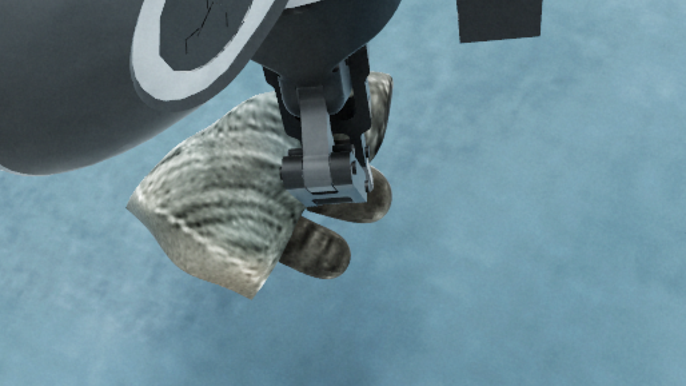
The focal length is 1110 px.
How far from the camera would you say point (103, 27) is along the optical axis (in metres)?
0.192

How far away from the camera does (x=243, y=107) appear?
0.491 metres

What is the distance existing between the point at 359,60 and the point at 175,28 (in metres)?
0.199

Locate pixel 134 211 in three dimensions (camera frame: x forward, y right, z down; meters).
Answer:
(0.516, -0.097, 0.009)

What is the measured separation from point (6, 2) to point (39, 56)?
0.45 inches

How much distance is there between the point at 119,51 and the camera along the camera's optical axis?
19.7 centimetres

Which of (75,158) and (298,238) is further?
(298,238)

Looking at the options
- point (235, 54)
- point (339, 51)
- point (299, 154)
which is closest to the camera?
point (235, 54)

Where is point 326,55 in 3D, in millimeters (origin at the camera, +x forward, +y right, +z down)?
(366, -5, -45)

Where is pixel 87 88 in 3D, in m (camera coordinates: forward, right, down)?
(0.200, -0.046, -0.019)

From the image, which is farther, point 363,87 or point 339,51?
point 363,87

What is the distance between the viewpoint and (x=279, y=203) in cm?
49.3

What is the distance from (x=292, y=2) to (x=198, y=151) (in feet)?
0.624

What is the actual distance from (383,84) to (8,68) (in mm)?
315

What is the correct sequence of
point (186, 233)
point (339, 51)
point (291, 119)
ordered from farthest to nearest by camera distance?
1. point (186, 233)
2. point (291, 119)
3. point (339, 51)

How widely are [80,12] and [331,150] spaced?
0.694ft

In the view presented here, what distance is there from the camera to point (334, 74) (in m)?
0.380

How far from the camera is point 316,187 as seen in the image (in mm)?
390

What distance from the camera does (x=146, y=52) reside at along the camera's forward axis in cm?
20.5

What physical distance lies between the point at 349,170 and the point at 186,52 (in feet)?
0.560

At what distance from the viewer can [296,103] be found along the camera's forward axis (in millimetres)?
387

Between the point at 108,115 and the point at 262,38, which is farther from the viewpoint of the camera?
the point at 262,38

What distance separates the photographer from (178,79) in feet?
0.717
